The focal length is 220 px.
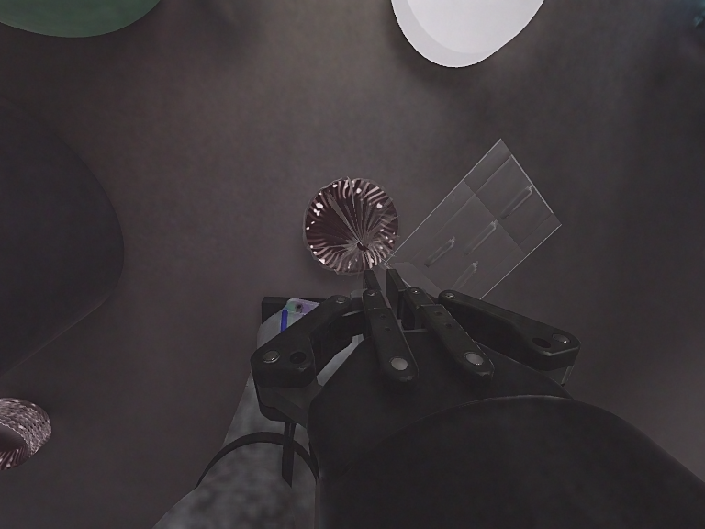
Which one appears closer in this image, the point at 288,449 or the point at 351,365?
the point at 351,365

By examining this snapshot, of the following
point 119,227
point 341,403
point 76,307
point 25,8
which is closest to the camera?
point 341,403

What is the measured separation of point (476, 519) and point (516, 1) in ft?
1.687

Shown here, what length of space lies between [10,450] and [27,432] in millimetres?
87

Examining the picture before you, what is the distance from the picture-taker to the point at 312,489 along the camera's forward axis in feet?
0.672

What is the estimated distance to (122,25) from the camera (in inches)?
11.40

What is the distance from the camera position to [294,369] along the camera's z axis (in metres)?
0.076

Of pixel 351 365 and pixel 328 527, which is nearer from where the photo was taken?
pixel 328 527

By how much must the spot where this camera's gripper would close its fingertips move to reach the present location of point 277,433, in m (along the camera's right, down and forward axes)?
(-0.098, 0.162, 0.059)

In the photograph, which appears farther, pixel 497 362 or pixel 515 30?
pixel 515 30

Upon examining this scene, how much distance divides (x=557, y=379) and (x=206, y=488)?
8.33 inches

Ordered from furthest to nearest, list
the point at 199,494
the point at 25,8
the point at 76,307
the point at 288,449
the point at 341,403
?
the point at 76,307 → the point at 25,8 → the point at 288,449 → the point at 199,494 → the point at 341,403

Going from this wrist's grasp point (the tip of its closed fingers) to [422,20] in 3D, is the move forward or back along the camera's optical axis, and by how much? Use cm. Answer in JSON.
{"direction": "forward", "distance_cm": 12.2}

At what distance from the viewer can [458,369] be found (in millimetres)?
73

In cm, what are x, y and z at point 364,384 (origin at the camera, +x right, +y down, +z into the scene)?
(0.4, 3.9, 7.3)

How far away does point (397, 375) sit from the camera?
6.8cm

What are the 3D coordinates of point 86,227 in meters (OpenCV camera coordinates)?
(-0.372, -0.052, 0.313)

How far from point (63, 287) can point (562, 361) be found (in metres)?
0.496

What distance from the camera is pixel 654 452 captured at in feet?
0.111

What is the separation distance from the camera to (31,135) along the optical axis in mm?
285

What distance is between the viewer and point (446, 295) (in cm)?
12.3

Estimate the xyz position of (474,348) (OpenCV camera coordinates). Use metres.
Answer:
(0.042, 0.029, 0.078)

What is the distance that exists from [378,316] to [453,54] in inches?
16.20

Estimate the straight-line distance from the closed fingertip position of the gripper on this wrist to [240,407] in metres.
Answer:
0.255

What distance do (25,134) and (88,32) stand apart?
0.151 metres

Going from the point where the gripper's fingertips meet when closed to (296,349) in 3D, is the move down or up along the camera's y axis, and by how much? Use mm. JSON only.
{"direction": "down", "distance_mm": 19}

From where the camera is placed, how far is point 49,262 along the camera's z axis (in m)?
0.265
